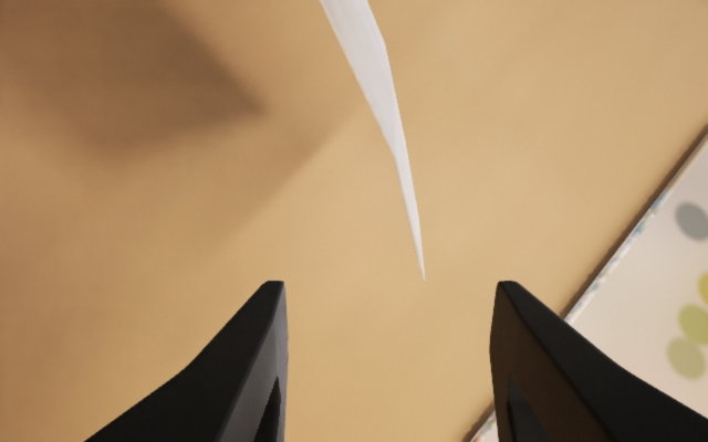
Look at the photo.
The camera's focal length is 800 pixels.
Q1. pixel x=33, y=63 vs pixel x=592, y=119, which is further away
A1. Pixel x=592, y=119

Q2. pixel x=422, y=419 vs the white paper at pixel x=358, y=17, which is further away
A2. Pixel x=422, y=419

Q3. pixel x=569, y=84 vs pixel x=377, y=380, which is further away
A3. Pixel x=569, y=84

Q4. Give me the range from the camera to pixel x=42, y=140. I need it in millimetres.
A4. Around 244 millimeters

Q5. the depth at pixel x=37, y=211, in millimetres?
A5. Around 239 millimeters

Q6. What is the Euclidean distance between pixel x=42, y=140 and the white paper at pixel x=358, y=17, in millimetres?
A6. Around 122 millimeters

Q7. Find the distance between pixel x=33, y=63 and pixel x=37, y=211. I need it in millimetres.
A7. Around 47 millimeters

